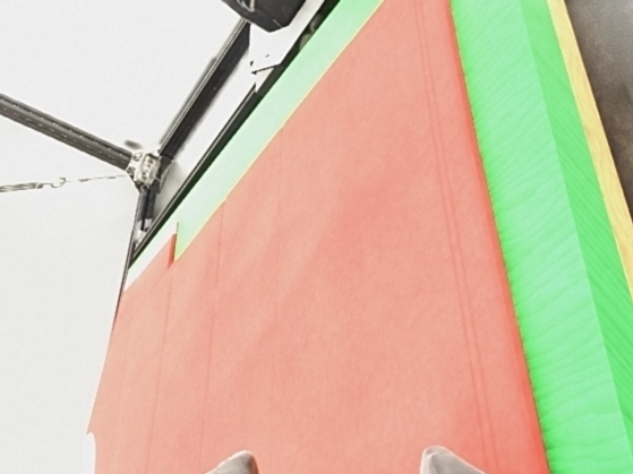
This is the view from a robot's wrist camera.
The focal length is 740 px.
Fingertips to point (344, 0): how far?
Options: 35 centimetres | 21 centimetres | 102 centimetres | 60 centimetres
35 centimetres
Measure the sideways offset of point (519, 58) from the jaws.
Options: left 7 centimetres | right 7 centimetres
right 7 centimetres
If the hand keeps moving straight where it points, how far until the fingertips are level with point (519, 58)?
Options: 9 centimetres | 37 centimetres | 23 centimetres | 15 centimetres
15 centimetres
